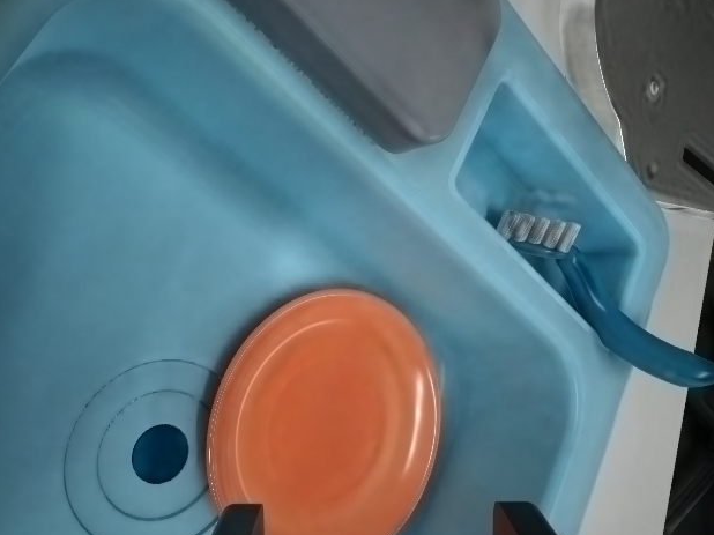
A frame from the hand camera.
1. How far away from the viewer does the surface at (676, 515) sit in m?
Roughly 1.741 metres.
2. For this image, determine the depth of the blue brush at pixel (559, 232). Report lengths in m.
Roughly 0.234 metres.
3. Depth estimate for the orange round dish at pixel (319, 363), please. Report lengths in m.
Roughly 0.236 metres.
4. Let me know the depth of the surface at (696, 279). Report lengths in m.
Roughly 0.480 metres.
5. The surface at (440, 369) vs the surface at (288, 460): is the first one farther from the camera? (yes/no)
Yes.
